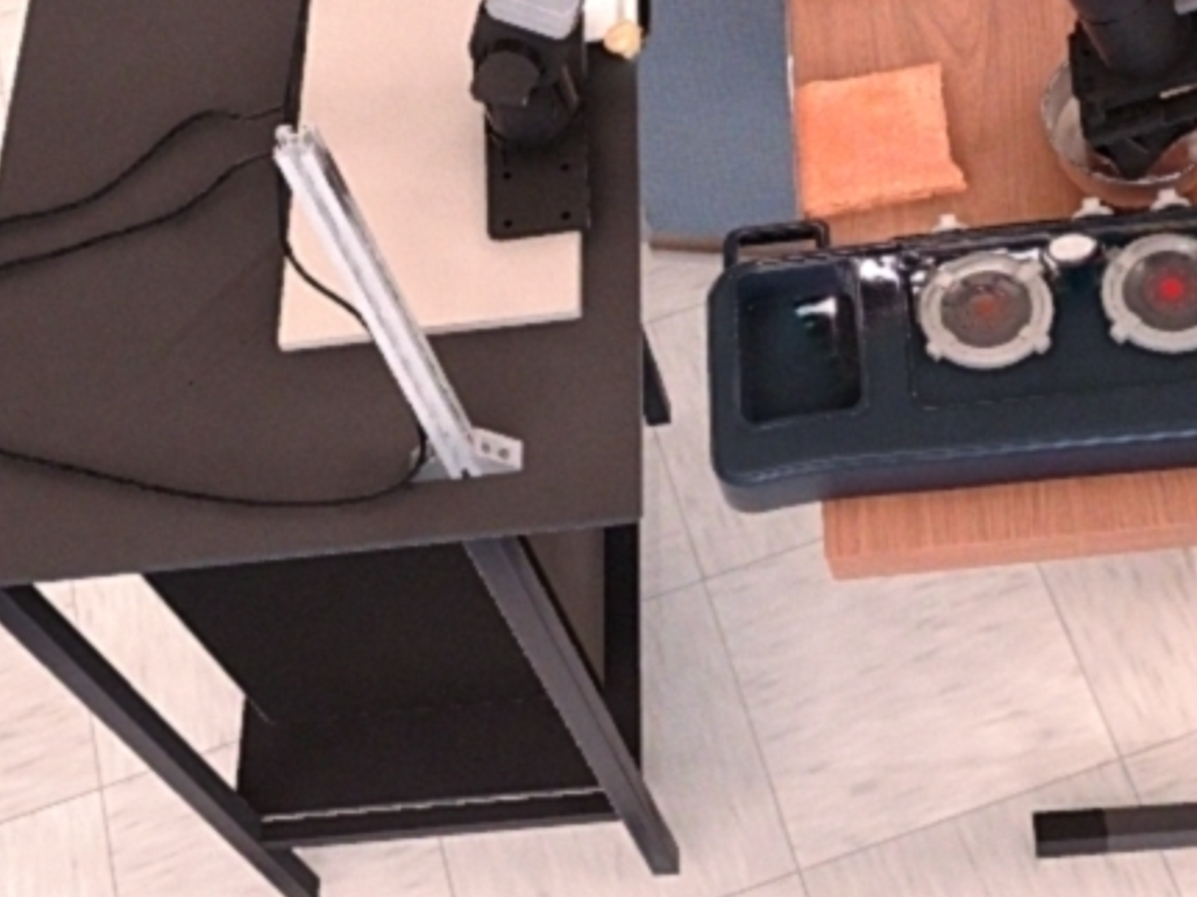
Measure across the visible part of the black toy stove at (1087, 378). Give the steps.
Physical size ~ 16.5 cm
Edges: (1071, 217), (1098, 475)
Size in pixels = sqrt((1098 - 1071)**2 + (475 - 217)**2) = 259 px
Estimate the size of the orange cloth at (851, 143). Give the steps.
Physical size ~ 9.9 cm
Edges: (799, 152), (946, 129)
Size in pixels = sqrt((946 - 799)**2 + (152 - 129)**2) = 149 px
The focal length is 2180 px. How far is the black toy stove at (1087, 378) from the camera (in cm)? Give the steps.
Distance from the camera = focal length * physical size / size in pixels = 2180 * 16.5 / 259 = 138.9 cm
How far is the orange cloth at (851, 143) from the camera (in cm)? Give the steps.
Distance from the camera = focal length * physical size / size in pixels = 2180 * 9.9 / 149 = 144.8 cm
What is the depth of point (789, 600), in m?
2.09
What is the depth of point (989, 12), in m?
1.51
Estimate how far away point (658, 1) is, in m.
1.98
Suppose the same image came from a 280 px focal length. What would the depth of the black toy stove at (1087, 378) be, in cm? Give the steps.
Distance from the camera = focal length * physical size / size in pixels = 280 * 16.5 / 259 = 17.8 cm
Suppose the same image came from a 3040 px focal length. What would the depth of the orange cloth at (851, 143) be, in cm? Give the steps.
Distance from the camera = focal length * physical size / size in pixels = 3040 * 9.9 / 149 = 202.0 cm
